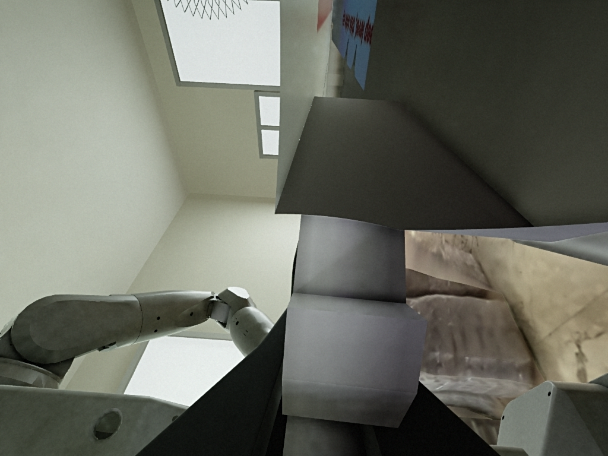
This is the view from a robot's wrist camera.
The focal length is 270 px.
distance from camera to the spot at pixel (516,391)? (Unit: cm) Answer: About 102.9 cm
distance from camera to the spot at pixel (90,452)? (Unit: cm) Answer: About 28.2 cm
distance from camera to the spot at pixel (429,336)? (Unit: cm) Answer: About 108.7 cm
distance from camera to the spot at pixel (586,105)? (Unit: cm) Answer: About 1.5 cm
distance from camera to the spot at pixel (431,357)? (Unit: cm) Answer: About 102.6 cm
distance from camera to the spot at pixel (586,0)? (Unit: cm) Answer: About 1.6 cm
